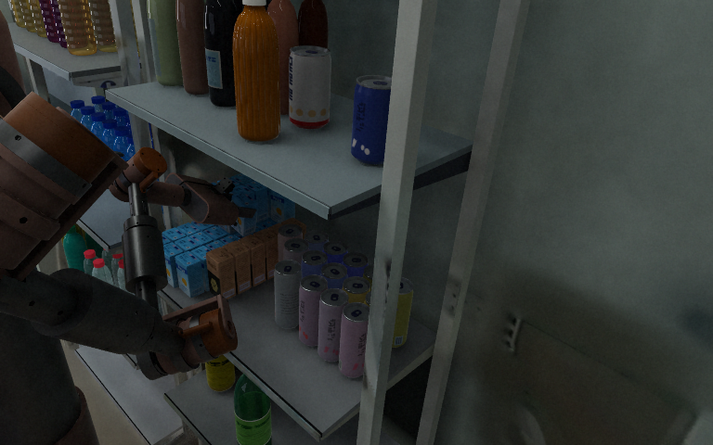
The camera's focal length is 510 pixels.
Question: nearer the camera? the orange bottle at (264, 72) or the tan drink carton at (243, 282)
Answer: orange bottle

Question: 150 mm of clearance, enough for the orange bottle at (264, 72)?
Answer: Yep

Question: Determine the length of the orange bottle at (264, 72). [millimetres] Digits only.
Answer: 191

